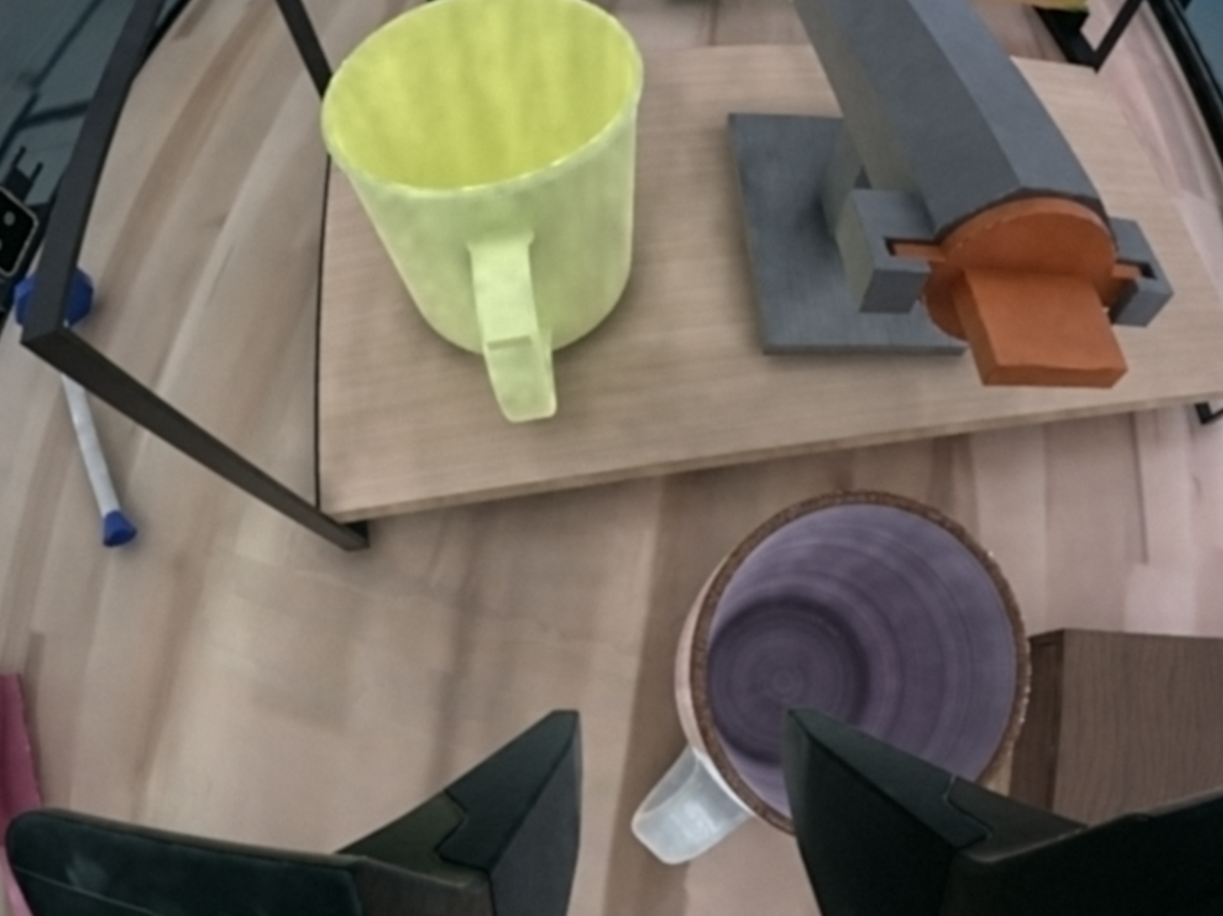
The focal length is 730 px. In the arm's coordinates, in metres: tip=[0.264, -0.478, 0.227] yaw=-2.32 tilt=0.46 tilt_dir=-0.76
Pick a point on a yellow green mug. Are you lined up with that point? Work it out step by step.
Yellow green mug: pixel (530, 243)
Spot straight below the gripper: (650, 720)
Offset right in the picture ≈ -0.032 m
Offset up in the picture ≈ 0.119 m
Picture right, in the arm's axes = (cos(yaw), sin(yaw)) = (cos(-2.32), sin(-2.32)) = (-0.681, -0.732)
Picture up, in the arm's axes = (-sin(yaw), cos(yaw)) = (0.732, -0.681)
Move = offset right · picture right + offset up · picture up = -0.032 · (-0.681, -0.732) + 0.119 · (0.732, -0.681) = (0.109, -0.058) m
Target = tip + move = (0.264, -0.478) + (0.109, -0.058) = (0.373, -0.536) m
Distance to move = √(0.109² + (-0.058)²) = 0.123 m
Lined up (within 0.02 m)? 0.123 ≥ 0.02, so no
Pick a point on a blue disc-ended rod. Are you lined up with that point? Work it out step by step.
Blue disc-ended rod: pixel (120, 524)
Spot straight below the gripper: (650, 720)
Offset right in the picture ≈ -0.220 m
Offset up in the picture ≈ 0.071 m
Picture right, in the arm's axes = (cos(yaw), sin(yaw)) = (cos(-2.32), sin(-2.32)) = (-0.681, -0.732)
Picture up, in the arm's axes = (-sin(yaw), cos(yaw)) = (0.732, -0.681)
Move = offset right · picture right + offset up · picture up = -0.220 · (-0.681, -0.732) + 0.071 · (0.732, -0.681) = (0.202, 0.113) m
Target = tip + move = (0.264, -0.478) + (0.202, 0.113) = (0.466, -0.365) m
Distance to move = √(0.202² + 0.113²) = 0.231 m
Lined up (within 0.02 m)? 0.231 ≥ 0.02, so no
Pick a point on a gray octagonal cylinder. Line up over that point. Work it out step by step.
Gray octagonal cylinder: pixel (828, 227)
Spot straight below the gripper: (650, 720)
Offset right in the picture ≈ 0.068 m
Offset up in the picture ≈ 0.169 m
Picture right, in the arm's axes = (cos(yaw), sin(yaw)) = (cos(-2.32), sin(-2.32)) = (-0.681, -0.732)
Picture up, in the arm's axes = (-sin(yaw), cos(yaw)) = (0.732, -0.681)
Move = offset right · picture right + offset up · picture up = 0.068 · (-0.681, -0.732) + 0.169 · (0.732, -0.681) = (0.077, -0.165) m
Target = tip + move = (0.264, -0.478) + (0.077, -0.165) = (0.341, -0.643) m
Distance to move = √(0.077² + (-0.165)²) = 0.182 m
Already lined up (within 0.02 m)? 0.182 ≥ 0.02, so no
